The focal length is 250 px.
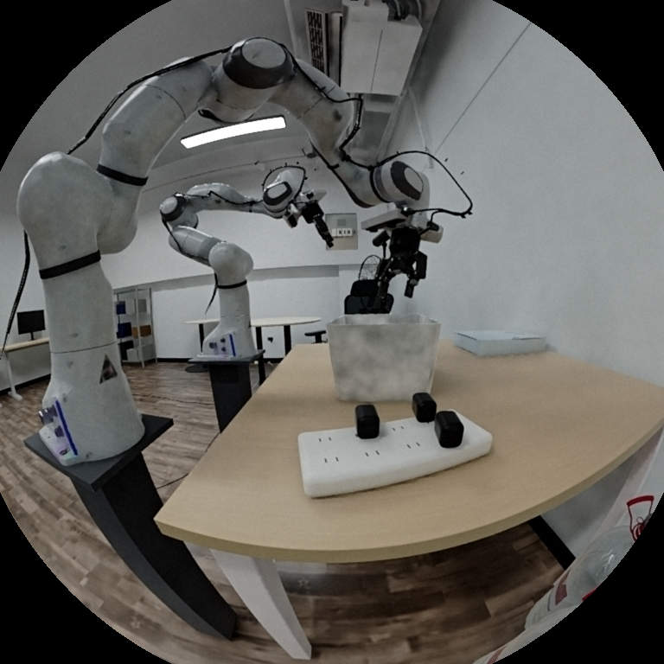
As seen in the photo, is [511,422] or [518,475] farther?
[511,422]

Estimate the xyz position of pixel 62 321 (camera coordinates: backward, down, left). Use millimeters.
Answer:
(-180, -13, 322)

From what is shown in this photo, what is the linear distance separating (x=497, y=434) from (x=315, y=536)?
0.952 feet

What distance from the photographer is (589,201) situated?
444 mm

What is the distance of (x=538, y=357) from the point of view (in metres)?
0.677

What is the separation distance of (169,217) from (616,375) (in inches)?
59.91

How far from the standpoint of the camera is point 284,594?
0.244m

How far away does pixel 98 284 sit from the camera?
0.722ft

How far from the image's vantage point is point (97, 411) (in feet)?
0.694

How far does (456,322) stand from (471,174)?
1.006 metres

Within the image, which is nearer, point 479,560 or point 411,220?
point 411,220

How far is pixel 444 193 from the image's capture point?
1.579 metres

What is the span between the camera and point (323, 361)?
2.662 feet

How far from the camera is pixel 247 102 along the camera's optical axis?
27.3 centimetres

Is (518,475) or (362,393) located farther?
(362,393)

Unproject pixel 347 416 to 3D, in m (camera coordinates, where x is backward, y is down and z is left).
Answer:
(-0.416, 0.143, -0.026)

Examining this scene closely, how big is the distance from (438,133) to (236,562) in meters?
2.371
